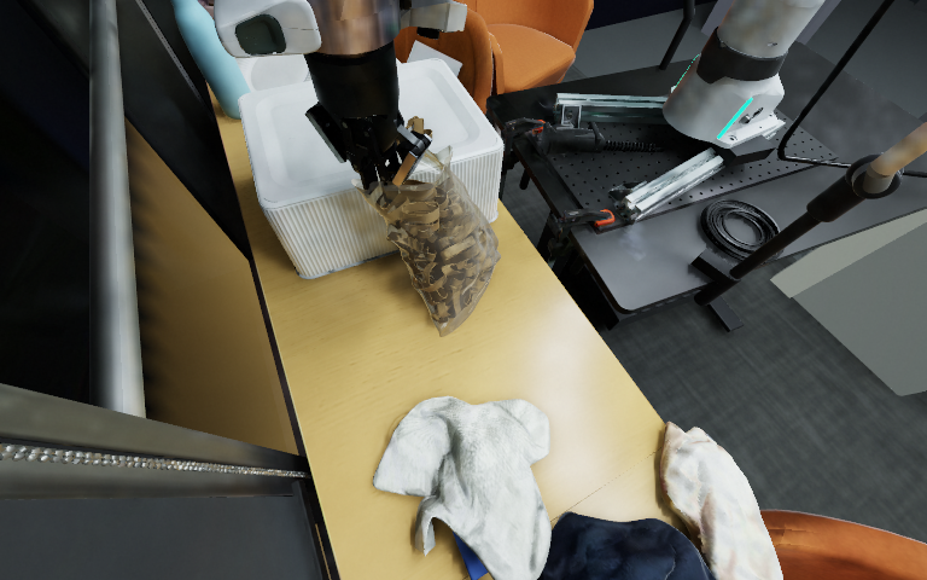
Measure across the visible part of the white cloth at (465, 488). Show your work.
Actual size ≈ 19.7 cm
Edges: (376, 488), (538, 488)
Apparent size = 538 − 376 = 162 px
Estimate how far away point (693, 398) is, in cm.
127.0
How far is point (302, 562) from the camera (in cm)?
42.7
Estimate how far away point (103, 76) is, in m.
0.546
